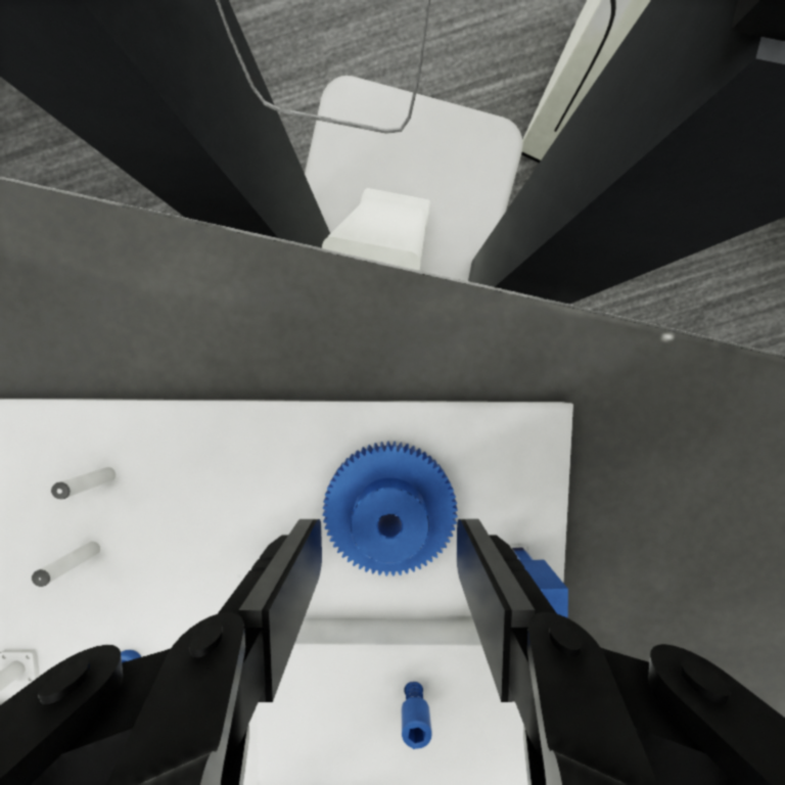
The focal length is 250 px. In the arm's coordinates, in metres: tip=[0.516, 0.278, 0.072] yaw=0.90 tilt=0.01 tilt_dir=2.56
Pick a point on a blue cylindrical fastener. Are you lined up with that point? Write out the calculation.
Blue cylindrical fastener: at (413, 718)
Spot straight below the gripper: (390, 497)
Offset right in the image ≈ 0.010 m
Offset up in the image ≈ -0.080 m
Image right, in the arm's axes = (cos(yaw), sin(yaw)) = (cos(0.90), sin(0.90)) = (0.622, 0.783)
Image up, in the arm's axes = (-sin(yaw), cos(yaw)) = (-0.783, 0.622)
Move = offset right × image right + offset up × image up = 0.010 × (0.622, 0.783) + (-0.080) × (-0.783, 0.622) = (0.069, -0.042) m
Target = tip + move = (0.516, 0.278) + (0.069, -0.042) = (0.585, 0.236) m
Distance to move = √(0.069² + (-0.042)²) = 0.081 m
Lined up (within 0.02 m)? 0.081 ≥ 0.02, so no
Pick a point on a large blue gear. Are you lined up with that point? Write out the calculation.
Large blue gear: at (367, 502)
Spot straight below the gripper: (390, 497)
Offset right in the image ≈ -0.009 m
Offset up in the image ≈ 0.008 m (measured parallel to the ground, though from here the point appears below the landing spot)
Image right, in the arm's axes = (cos(yaw), sin(yaw)) = (cos(0.90), sin(0.90)) = (0.622, 0.783)
Image up, in the arm's axes = (-sin(yaw), cos(yaw)) = (-0.783, 0.622)
Move = offset right × image right + offset up × image up = -0.009 × (0.622, 0.783) + 0.008 × (-0.783, 0.622) = (-0.012, -0.002) m
Target = tip + move = (0.516, 0.278) + (-0.012, -0.002) = (0.504, 0.276) m
Distance to move = √((-0.012)² + (-0.002)²) = 0.012 m
Lined up (within 0.02 m)? 0.012 < 0.02, so yes
